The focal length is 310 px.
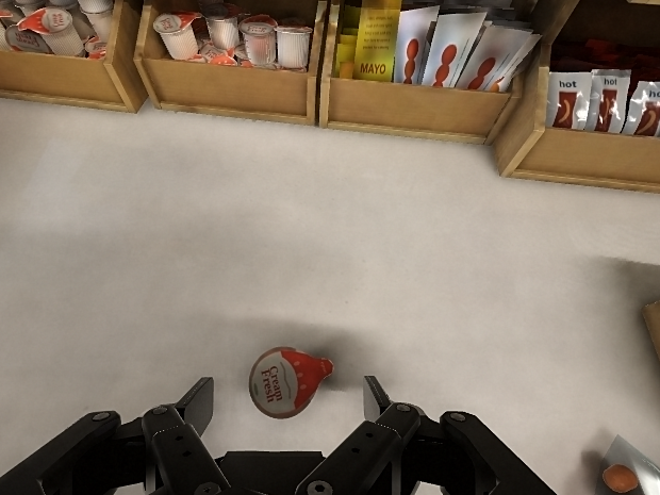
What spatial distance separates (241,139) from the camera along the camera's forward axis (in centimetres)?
29.2

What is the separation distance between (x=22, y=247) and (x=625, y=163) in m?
0.475

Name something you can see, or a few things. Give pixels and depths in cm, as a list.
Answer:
- hot sauce sachet [654,110]: 25.9 cm
- creamer cup [284,385]: 16.2 cm

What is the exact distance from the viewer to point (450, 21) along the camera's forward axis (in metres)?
0.236

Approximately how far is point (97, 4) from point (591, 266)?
18.40 inches

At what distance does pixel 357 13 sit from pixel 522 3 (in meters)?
0.136

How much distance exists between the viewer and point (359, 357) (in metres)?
0.201

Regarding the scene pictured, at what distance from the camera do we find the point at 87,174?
25.8 cm

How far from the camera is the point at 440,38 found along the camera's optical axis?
24.5 cm

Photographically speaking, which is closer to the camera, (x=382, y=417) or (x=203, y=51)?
(x=382, y=417)

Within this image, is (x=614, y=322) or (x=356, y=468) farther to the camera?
(x=614, y=322)

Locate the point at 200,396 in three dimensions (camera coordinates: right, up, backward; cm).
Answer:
(-6.0, -6.8, -14.0)

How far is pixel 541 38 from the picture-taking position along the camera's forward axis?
0.252 meters

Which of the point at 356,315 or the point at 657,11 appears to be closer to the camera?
the point at 356,315

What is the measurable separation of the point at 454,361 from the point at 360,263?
87 millimetres

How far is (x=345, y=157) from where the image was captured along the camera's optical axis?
0.952 feet

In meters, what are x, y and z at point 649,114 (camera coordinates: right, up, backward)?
(0.244, 0.103, -0.261)

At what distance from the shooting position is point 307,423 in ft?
0.591
